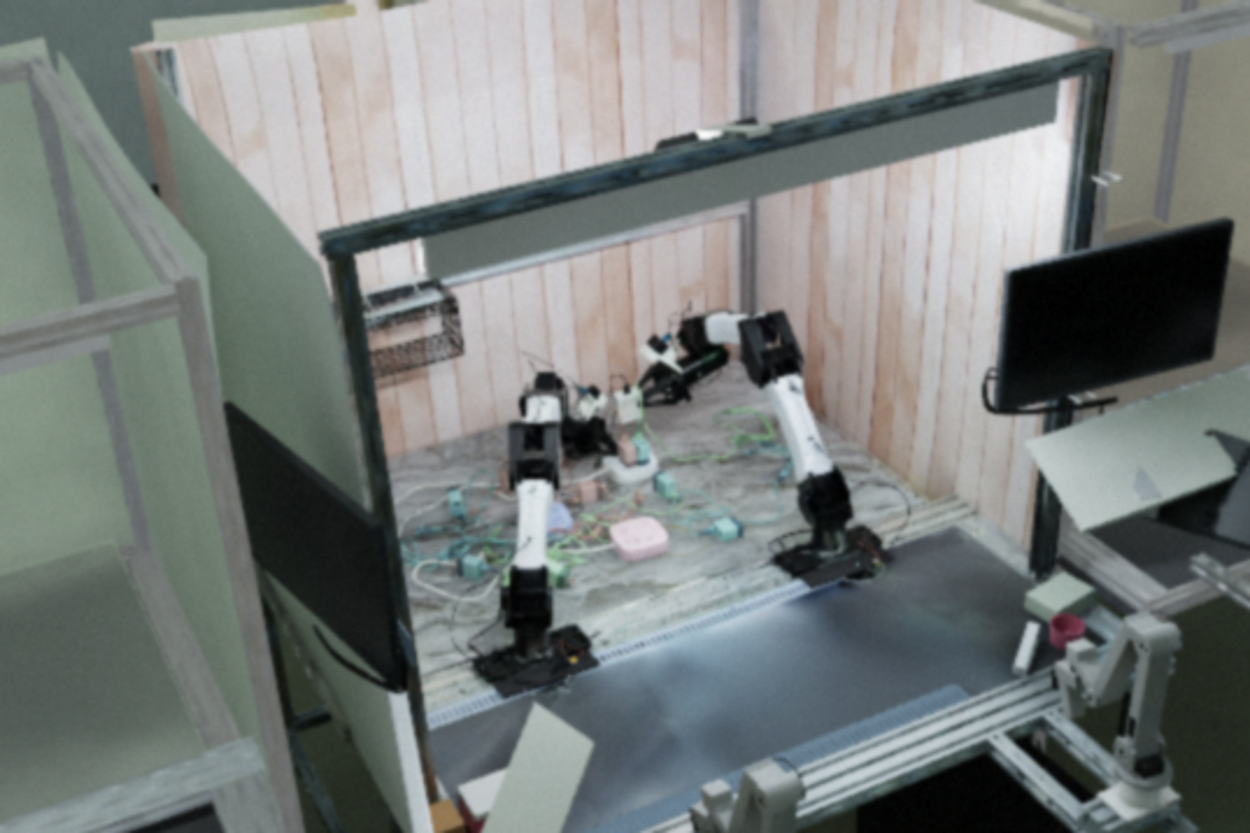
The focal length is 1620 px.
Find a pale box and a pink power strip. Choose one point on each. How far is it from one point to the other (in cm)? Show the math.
Pale box: pixel (1067, 601), depth ≈ 277.6 cm
Pink power strip: pixel (629, 540), depth ≈ 302.9 cm
Difference across the image ≈ 74.5 cm
Depth difference = 302.9 - 277.6 = 25.3 cm
Total distance = √(difference across the image² + depth difference²) = √(74.5² + 25.3²) = 78.7 cm
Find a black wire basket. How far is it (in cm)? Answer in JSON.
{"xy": [420, 315], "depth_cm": 316.2}
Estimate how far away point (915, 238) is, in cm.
307.4
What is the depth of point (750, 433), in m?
3.40
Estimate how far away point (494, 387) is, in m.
3.49
